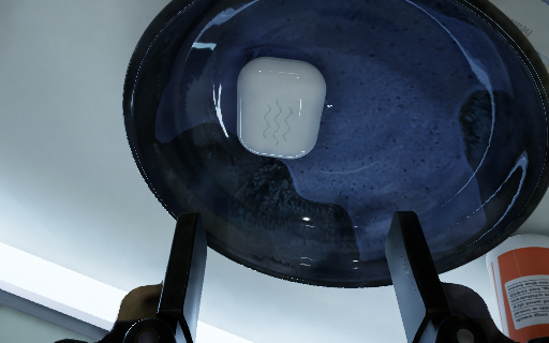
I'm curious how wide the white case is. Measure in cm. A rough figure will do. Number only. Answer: 4
